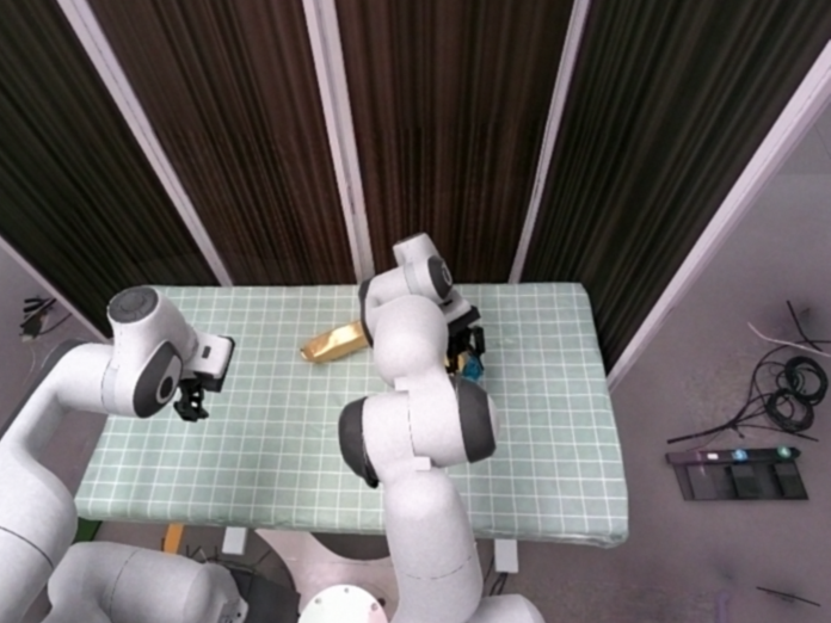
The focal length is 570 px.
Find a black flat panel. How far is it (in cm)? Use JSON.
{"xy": [781, 481], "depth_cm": 188.3}
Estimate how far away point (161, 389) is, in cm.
79.8
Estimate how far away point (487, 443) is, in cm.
71.9
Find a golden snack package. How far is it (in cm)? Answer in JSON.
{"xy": [328, 344], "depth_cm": 139.8}
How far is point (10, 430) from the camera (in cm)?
70.9
